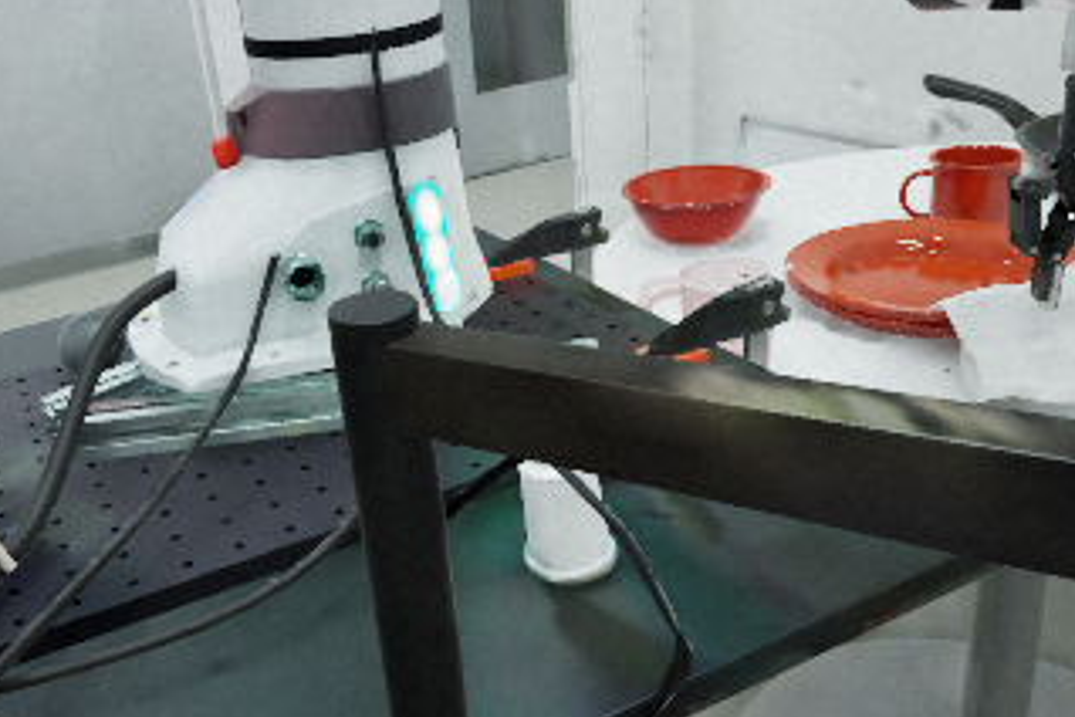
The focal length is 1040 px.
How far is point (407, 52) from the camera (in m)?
0.55
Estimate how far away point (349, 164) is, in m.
0.56
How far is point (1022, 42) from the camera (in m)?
1.70
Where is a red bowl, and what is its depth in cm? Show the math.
Location: (684, 218)
Edge pixels: (632, 204), (759, 204)
Size in the image = 759 - 632 = 127 px
Real size: about 13.6 cm
Distance from the camera = focal length * real size / size in the image = 1040 * 13.6 / 127 = 111.4 cm
